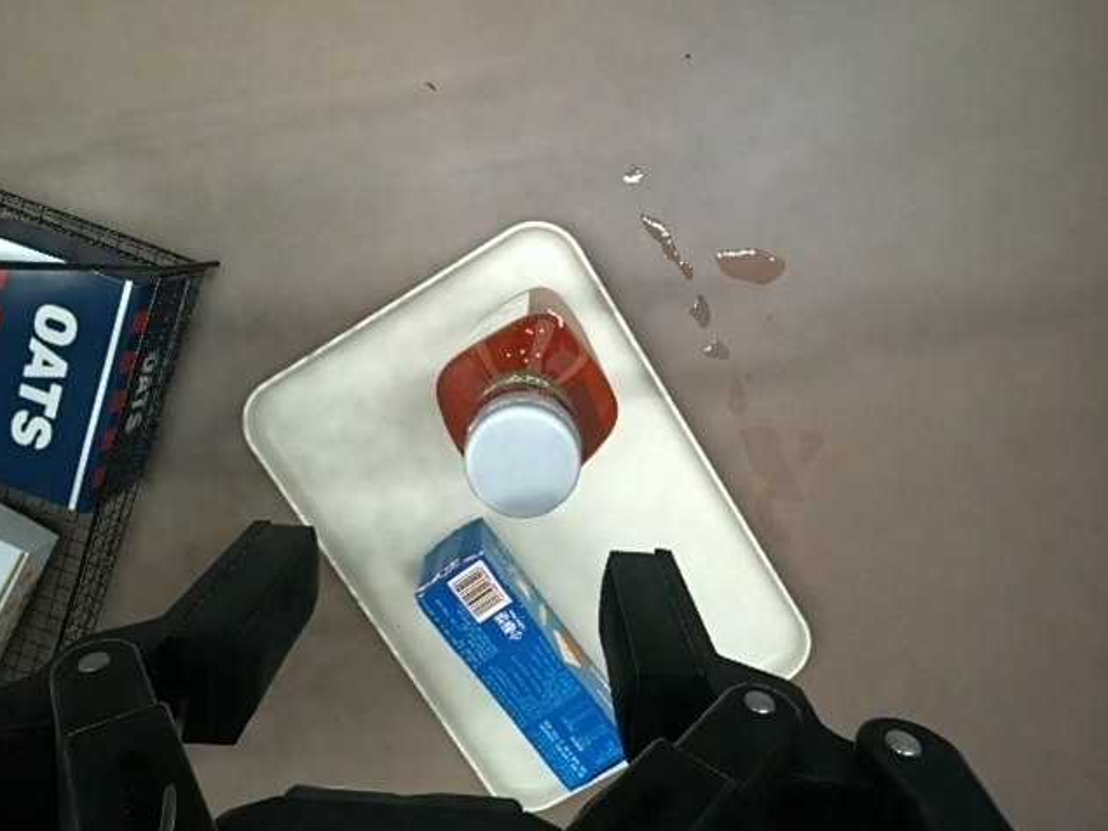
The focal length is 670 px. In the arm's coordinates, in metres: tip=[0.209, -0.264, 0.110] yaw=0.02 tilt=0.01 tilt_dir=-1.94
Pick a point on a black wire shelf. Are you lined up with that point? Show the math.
Black wire shelf: at (180, 269)
Going straight down, the gripper lands at: (482, 482)
Offset right in the image ≈ -0.204 m
Offset up in the image ≈ 0.050 m
Image right, in the arm's axes = (cos(yaw), sin(yaw)) = (cos(0.02), sin(0.02)) = (1.000, 0.020)
Image up, in the arm's axes = (-sin(yaw), cos(yaw)) = (-0.020, 1.000)
Move = offset right × image right + offset up × image up = -0.204 × (1.000, 0.020) + 0.050 × (-0.020, 1.000) = (-0.205, 0.046) m
Goal = tip + move = (0.209, -0.264) + (-0.205, 0.046) = (0.004, -0.218) m
Distance to move = √((-0.205)² + 0.046²) = 0.210 m
Lined up (within 0.02 m)? 0.210 ≥ 0.02, so no
